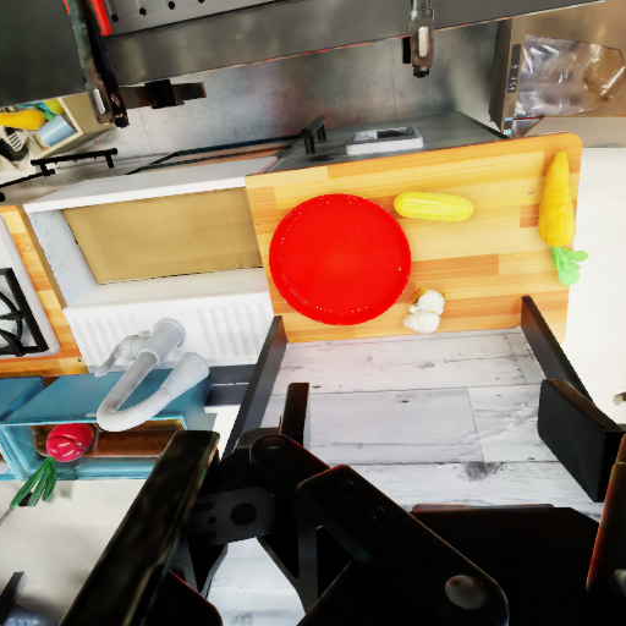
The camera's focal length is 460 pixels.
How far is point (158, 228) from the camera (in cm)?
70.8
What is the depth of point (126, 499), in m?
1.729
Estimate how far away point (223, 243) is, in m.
0.717
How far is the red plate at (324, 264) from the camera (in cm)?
59.6
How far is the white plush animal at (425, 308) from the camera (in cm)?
61.0
